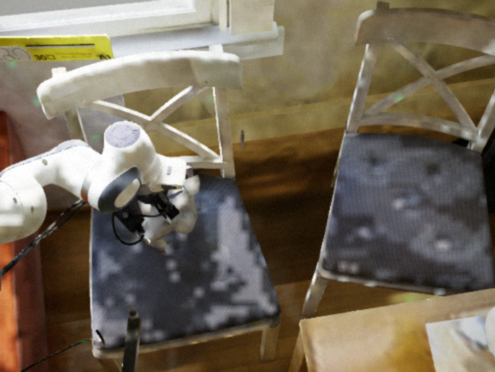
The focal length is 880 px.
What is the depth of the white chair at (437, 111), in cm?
215.1
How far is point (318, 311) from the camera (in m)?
2.612
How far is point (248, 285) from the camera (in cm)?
213.2
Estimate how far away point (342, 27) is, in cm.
226.8
